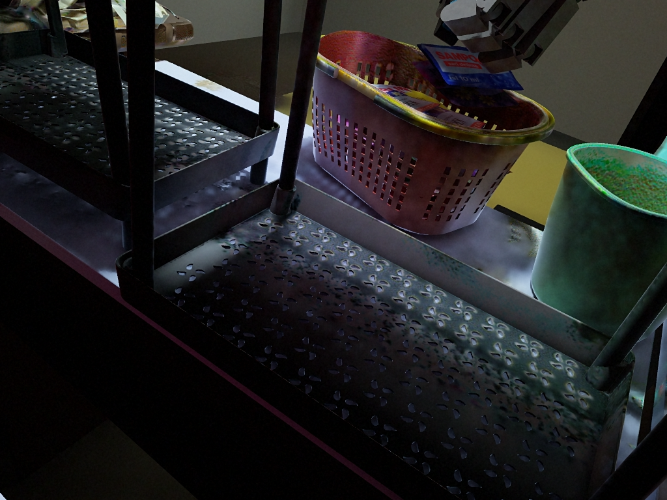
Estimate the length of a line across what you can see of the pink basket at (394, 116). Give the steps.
True size: about 22.1 cm
Edge pixels: (312, 92), (502, 180)
Size in the image = sqrt((502 - 312)^2 + (180 - 92)^2) = 209 px
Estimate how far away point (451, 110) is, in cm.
60.8
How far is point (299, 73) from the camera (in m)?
0.430
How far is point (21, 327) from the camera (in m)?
0.617
